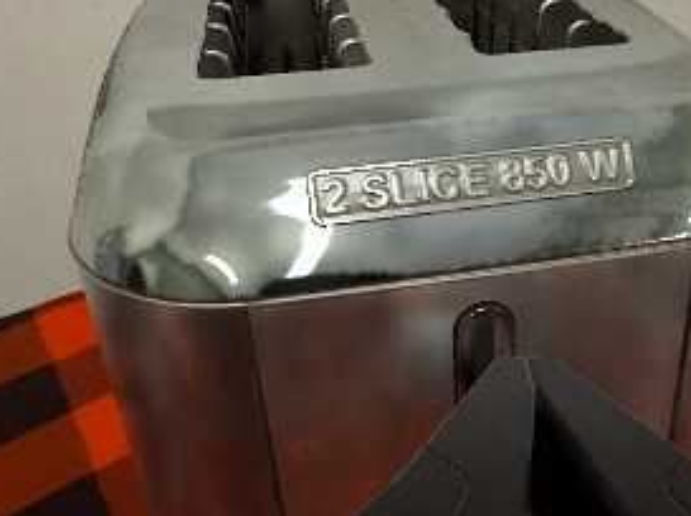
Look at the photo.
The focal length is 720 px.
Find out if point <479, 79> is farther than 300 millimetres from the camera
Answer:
no
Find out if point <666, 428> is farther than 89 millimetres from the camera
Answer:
yes
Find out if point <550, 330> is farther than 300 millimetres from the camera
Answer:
no
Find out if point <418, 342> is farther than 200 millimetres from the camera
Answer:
no
